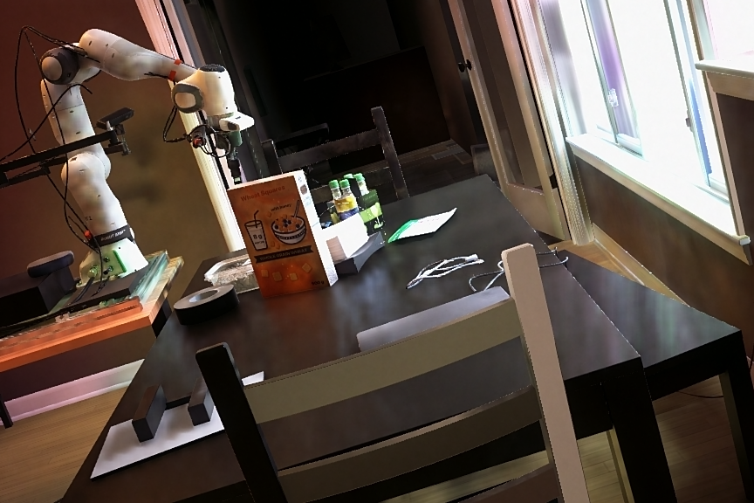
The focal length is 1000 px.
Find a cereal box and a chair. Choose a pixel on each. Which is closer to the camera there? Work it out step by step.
Cereal box: pixel (271, 206), depth ~ 238.8 cm
Chair: pixel (444, 341), depth ~ 116.9 cm
Compare the depths: 116.9 < 238.8
Closer to the camera: chair
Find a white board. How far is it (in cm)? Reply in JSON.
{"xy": [129, 438], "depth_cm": 177.7}
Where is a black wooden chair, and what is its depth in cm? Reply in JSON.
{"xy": [387, 146], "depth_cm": 320.9}
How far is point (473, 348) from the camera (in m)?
1.185
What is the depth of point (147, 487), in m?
1.564
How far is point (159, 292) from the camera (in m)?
3.019
